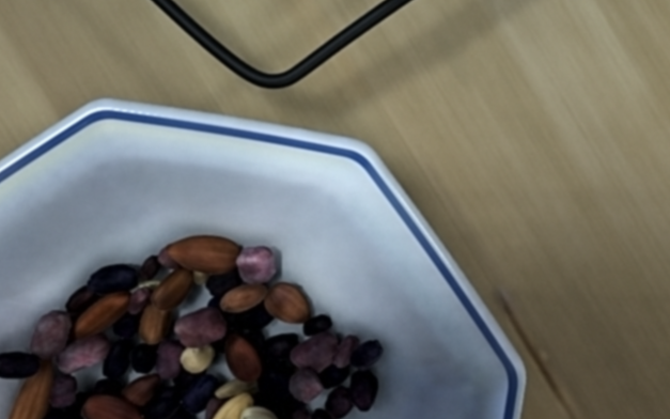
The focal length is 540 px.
Prompt: What depth would a depth sensor at the camera report for the almond seen at (239,365) in millimetres?
Response: Roughly 168 millimetres from the viewpoint.

Prompt: Estimate how far the almond seen at (239,365) lies from point (126,146) in the physical scene. Use millimetres.
Response: It's about 77 millimetres.

Prompt: What depth would a depth sensor at the camera report for point (9,181) in millimetres?
Response: It's roughly 123 millimetres from the lens.

Prompt: Is it point (126,146) or point (487,108) that's closer to the camera?
Response: Point (126,146), by the look of it.

Prompt: Tell me the distance between point (9,181) and point (638,204). Use millimetres.
Response: Straight line: 194 millimetres.

